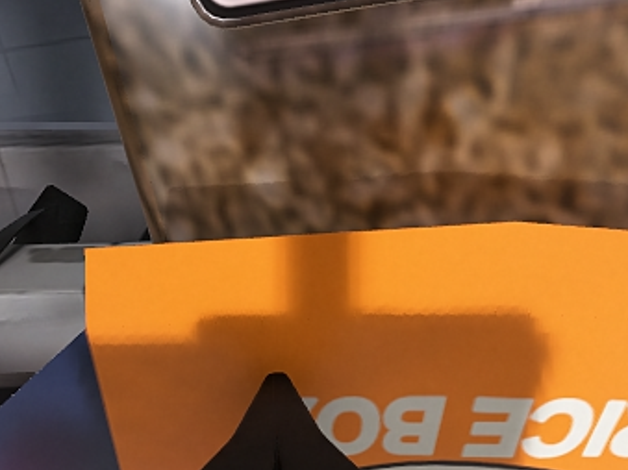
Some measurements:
Question: please estimate depth for the spot at pixel (178, 352)
Answer: About 10.6 cm from the camera.

Question: Where along the depth axis is the spot at pixel (241, 428), counting from the camera?
Answer: Its depth is about 8.0 cm.

Question: Tell me the distance between the camera and the spot at pixel (462, 332).
Answer: It's 11.0 cm away.

Question: What depth does the camera see the spot at pixel (54, 404) at?
Answer: The spot at pixel (54, 404) sits about 11.4 cm away.

Question: Please report the distance between the lens and the spot at pixel (254, 252).
Answer: 9.9 cm.

Question: Depth to the spot at pixel (239, 404), please.
Answer: Somewhere near 11.3 cm.

Question: depth of the spot at pixel (493, 372)
Answer: It's roughly 11.4 cm from the lens.

